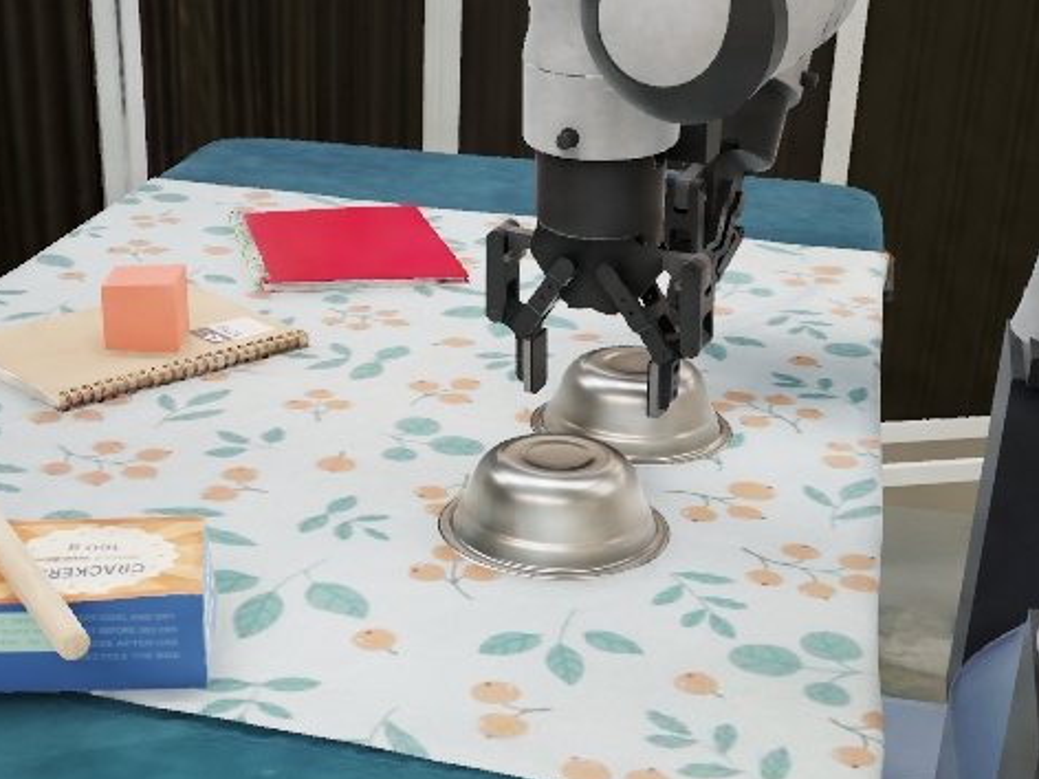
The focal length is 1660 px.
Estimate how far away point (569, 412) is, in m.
1.058
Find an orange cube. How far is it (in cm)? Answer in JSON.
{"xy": [135, 313], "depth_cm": 115.0}
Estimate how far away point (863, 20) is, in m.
2.139
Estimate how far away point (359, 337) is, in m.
1.230
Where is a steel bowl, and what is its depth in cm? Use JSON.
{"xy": [584, 496], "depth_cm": 89.8}
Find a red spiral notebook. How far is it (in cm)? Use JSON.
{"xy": [342, 232], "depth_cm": 145.0}
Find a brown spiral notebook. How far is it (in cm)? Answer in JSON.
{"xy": [69, 379], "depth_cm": 111.0}
